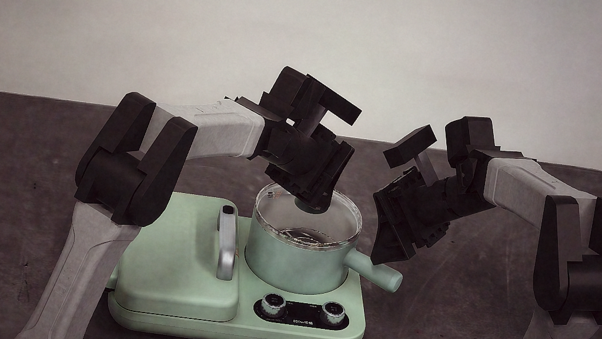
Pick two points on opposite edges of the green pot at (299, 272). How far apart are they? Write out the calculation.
Physical size ~ 22.8 cm
Edge pixels: (247, 242), (402, 276)
Size in pixels = sqrt((402 - 247)**2 + (276 - 242)**2) = 159 px
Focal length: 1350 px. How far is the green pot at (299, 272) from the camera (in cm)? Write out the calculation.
Depth = focal length * physical size / size in pixels = 1350 * 22.8 / 159 = 193.6 cm
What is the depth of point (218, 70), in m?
2.335
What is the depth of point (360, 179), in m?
2.311
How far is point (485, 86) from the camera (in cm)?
239.8
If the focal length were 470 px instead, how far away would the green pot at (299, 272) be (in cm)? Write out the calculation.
Depth = focal length * physical size / size in pixels = 470 * 22.8 / 159 = 67.4 cm
